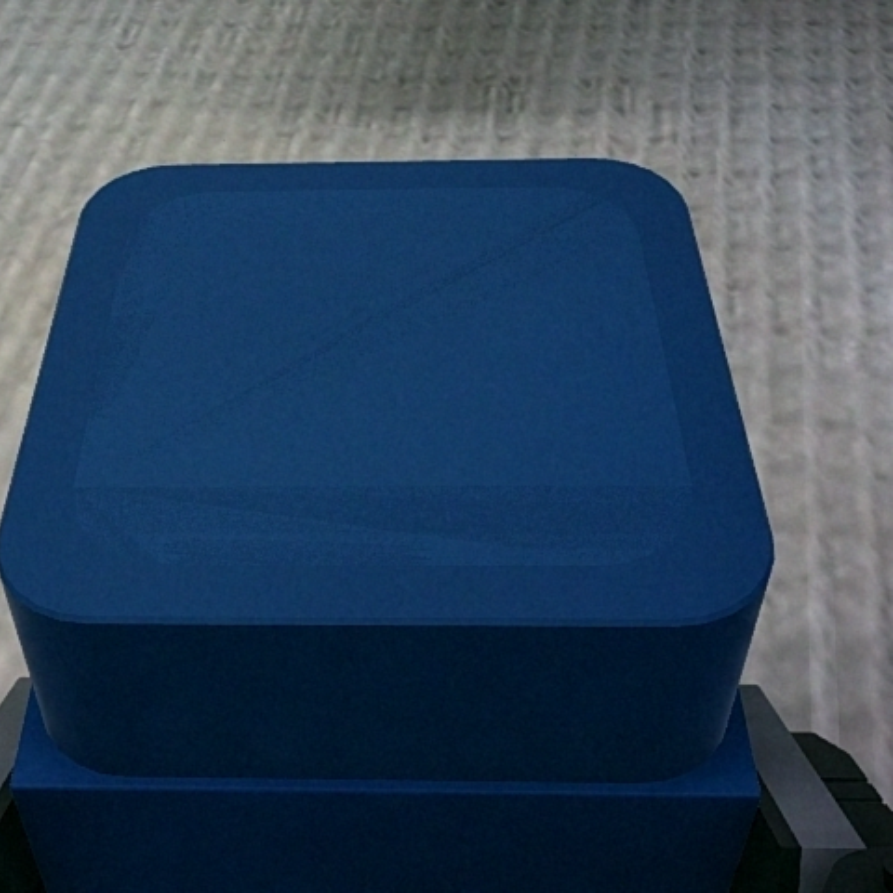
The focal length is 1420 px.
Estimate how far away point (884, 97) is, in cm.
29.7
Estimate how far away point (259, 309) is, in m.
0.130
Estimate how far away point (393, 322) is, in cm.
12.8
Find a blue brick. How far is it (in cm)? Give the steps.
Position in the image: (395, 447)
Edges: (0, 525), (769, 525)
Apparent size = 769 - 0 = 769 px
True size ≈ 6.0 cm
Depth = focal length × true size / apparent size = 1420 × 6.0 / 769 = 11.1 cm
